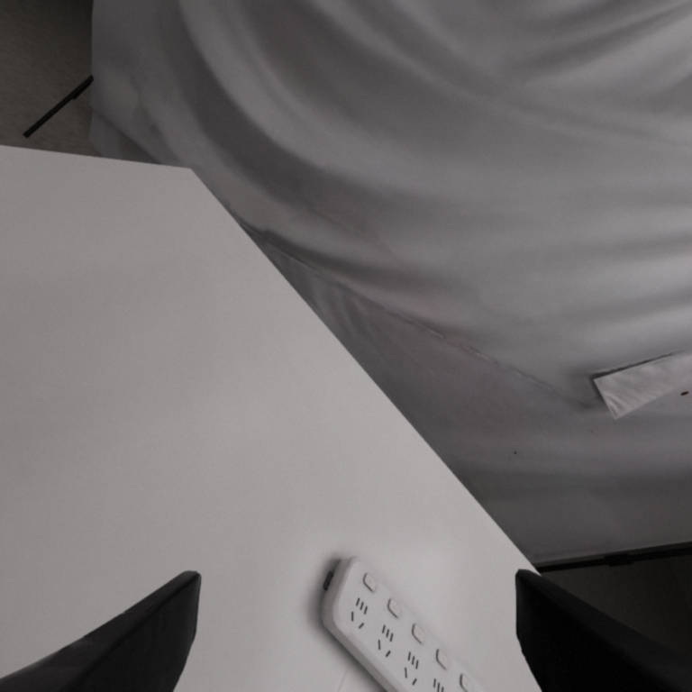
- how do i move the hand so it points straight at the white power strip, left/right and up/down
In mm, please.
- 41mm to the right / 220mm down.
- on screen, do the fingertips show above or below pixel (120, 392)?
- Below.
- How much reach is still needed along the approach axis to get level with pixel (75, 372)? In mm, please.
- Approx. 204mm.
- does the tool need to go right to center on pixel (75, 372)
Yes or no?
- No.
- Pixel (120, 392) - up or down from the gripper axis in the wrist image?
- Up.
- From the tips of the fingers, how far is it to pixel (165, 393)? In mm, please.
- Approx. 330mm.
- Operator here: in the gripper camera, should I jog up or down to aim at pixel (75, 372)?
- Up.
